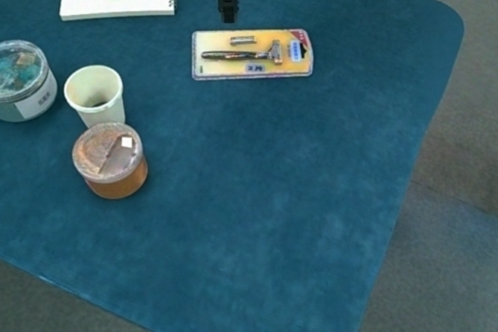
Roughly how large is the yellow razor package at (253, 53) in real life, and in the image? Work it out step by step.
Physical size ≈ 19.7 cm
Endpoints: (192, 56), (312, 52)
Size in pixels = √((312 - 192)² + (56 - 52)²) = 120 px
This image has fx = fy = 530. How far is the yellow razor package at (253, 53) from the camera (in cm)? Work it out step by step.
Distance from the camera = focal length · physical size / size in pixels = 530 · 19.7 / 120 = 87.0 cm
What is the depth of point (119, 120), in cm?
75.6
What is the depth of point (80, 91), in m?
0.742
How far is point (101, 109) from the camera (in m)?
0.698
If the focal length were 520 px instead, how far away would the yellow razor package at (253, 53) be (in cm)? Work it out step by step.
Distance from the camera = focal length · physical size / size in pixels = 520 · 19.7 / 120 = 85.4 cm
